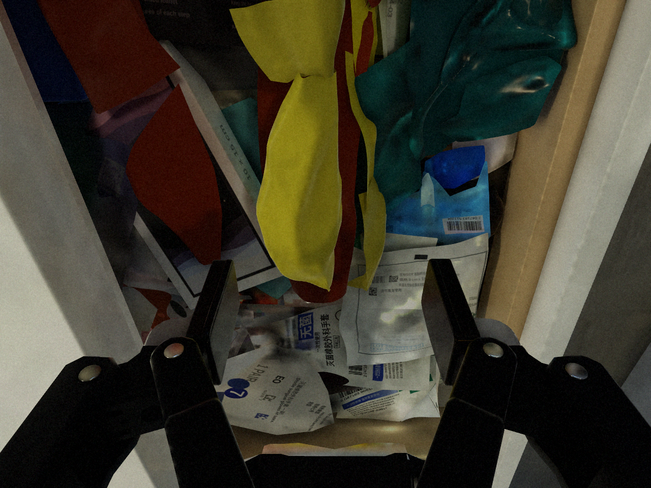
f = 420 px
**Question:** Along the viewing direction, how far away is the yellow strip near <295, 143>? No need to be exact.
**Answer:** 20 cm

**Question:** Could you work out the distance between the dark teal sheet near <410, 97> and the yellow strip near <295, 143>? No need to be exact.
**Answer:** 9 cm

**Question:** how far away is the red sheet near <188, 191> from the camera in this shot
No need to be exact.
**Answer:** 26 cm

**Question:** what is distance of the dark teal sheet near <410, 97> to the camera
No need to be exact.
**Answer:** 25 cm

